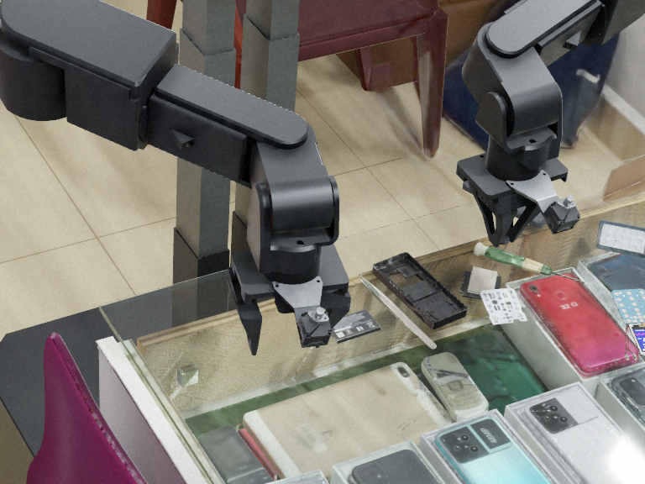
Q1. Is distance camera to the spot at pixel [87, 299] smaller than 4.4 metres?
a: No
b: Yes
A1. b

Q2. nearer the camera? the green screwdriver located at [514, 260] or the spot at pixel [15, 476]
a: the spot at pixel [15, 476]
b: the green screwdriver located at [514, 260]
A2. b

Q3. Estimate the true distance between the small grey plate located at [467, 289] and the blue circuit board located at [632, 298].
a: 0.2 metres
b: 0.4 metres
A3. a

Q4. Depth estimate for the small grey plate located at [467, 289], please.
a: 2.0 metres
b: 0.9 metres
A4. a

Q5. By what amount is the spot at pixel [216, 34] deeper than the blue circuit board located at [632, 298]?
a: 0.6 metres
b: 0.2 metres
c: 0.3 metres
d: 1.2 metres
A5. c

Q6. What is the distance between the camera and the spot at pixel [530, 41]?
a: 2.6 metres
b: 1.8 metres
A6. b

